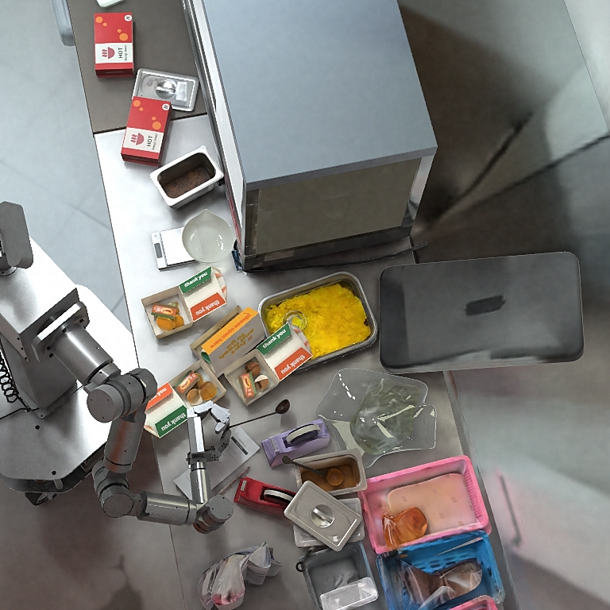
Let me know the depth of the pink basket seen at x=451, y=508. A rough figure will do.
4.1 m
What distance separates the dark tray lid seen at x=461, y=295 from the camera? A rough figure will do.
4.2 m
How much distance separates the camera from the food box seen at x=212, y=290? A rough figure will do.
4.2 m
At what distance from the camera does the spot at pixel x=6, y=140 appear? A rough figure will do.
5.2 m
Between the spot at pixel x=242, y=554 and the pink basket seen at x=451, y=508, what's the distance? A rough figure will do.
0.6 m
